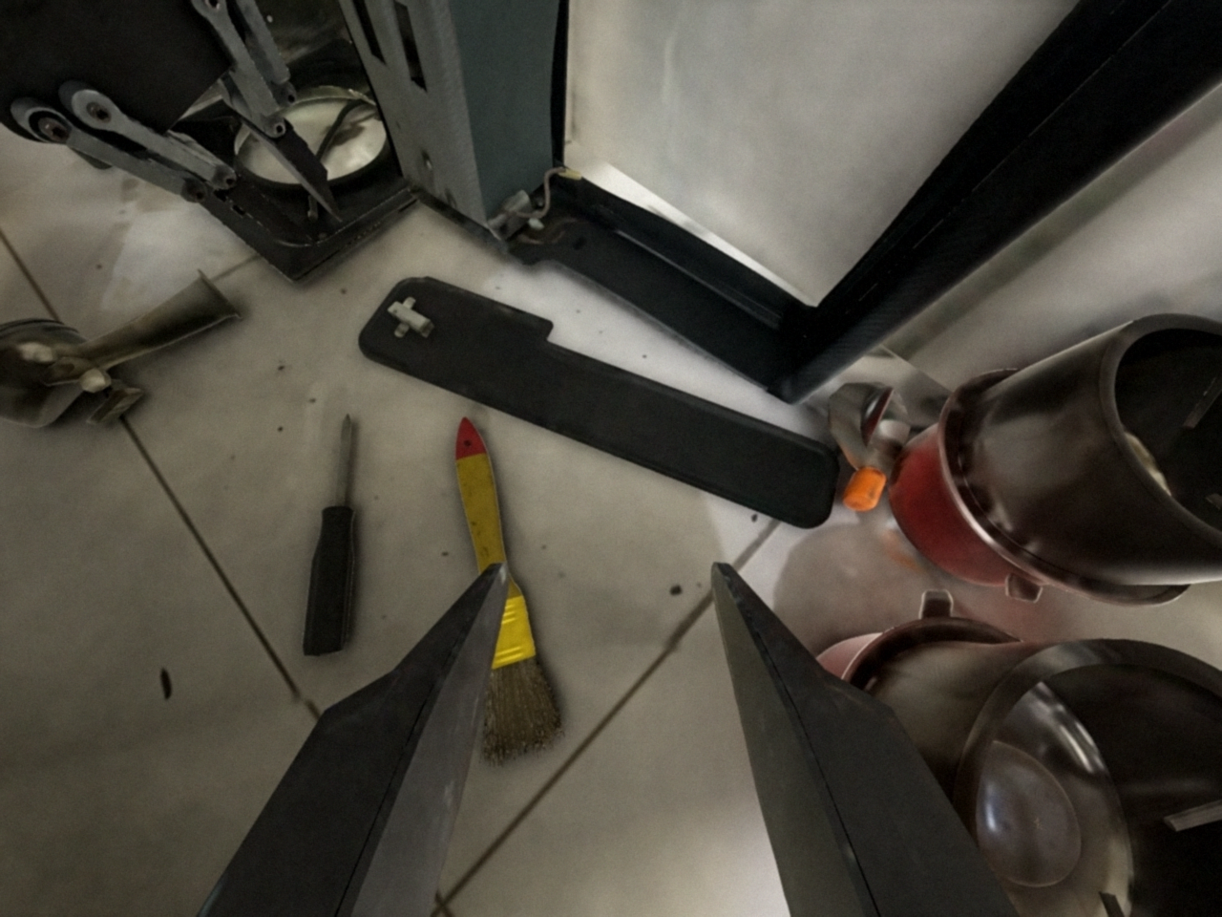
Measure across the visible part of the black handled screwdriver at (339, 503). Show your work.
Actual size ≈ 13.8 cm
Edge pixels: (322, 656), (349, 415)
Size in pixels = sqrt((349 - 322)^2 + (656 - 415)^2) = 243 px
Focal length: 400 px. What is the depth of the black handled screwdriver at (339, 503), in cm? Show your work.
Depth = focal length * actual size / size in pixels = 400 * 13.8 / 243 = 22.7 cm
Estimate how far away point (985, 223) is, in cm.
15.1
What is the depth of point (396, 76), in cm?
21.7
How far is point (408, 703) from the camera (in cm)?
4.8
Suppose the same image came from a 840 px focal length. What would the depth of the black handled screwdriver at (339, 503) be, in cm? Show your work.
Depth = focal length * actual size / size in pixels = 840 * 13.8 / 243 = 47.7 cm
